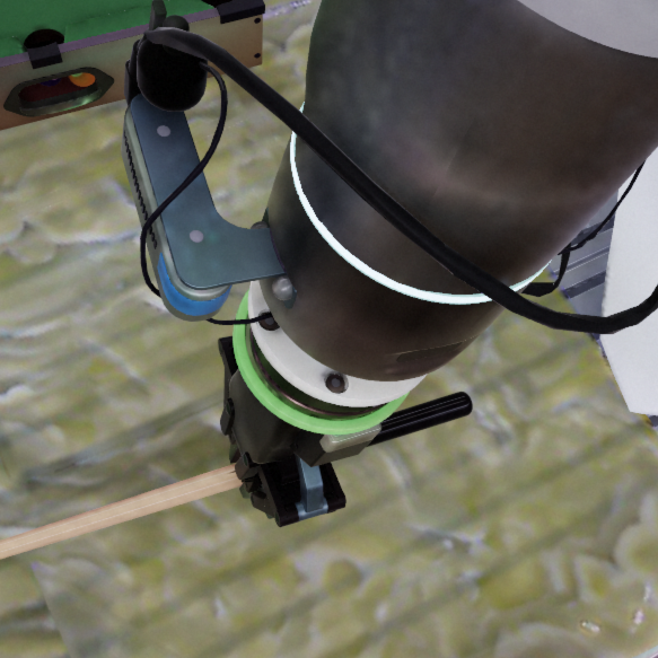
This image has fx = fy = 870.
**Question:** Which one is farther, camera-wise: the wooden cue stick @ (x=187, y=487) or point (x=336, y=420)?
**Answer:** the wooden cue stick @ (x=187, y=487)

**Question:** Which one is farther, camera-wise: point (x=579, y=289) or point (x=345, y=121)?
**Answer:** point (x=579, y=289)

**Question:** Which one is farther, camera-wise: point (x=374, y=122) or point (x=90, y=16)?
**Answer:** point (x=90, y=16)

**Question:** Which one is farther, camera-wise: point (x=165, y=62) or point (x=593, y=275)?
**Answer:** point (x=593, y=275)

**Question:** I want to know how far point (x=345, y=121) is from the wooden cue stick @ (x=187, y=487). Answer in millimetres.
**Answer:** 379 millimeters

